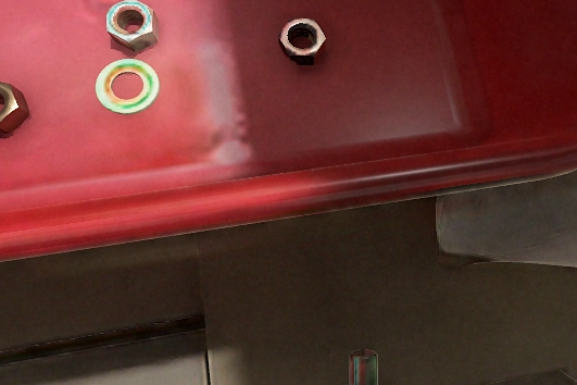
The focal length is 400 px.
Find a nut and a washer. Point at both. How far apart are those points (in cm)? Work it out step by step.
Nut: at (287, 46), depth: about 11.1 cm
Washer: at (125, 66), depth: about 11.0 cm
Difference in the image plane: about 4.5 cm
Depth difference = 11.1 - 11.0 = 0.1 cm
Total distance = sqrt(difference in the image plane^2 + depth difference^2) = sqrt(4.5^2 + 0.1^2) = 4.5 cm
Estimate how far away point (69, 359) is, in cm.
18.6
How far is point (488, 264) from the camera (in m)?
0.214
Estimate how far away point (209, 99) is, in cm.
11.1
